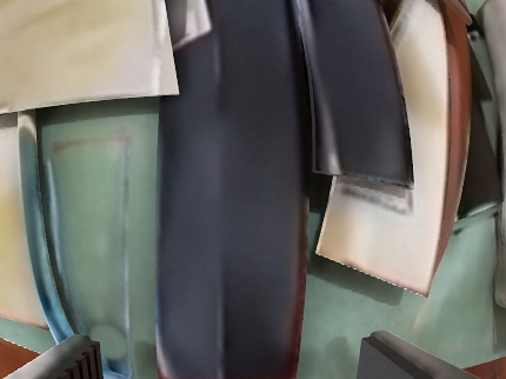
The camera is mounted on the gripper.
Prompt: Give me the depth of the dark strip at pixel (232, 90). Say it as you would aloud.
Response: Ten centimetres.

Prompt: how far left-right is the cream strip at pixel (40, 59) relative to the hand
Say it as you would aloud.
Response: Left: seven centimetres.

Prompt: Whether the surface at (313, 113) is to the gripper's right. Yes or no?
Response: Yes.

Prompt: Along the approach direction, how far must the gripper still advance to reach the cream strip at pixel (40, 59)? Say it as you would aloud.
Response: Two centimetres.

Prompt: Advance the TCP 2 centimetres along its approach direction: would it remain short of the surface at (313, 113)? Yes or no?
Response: No.

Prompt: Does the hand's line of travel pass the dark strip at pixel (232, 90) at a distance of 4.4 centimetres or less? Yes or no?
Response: No.

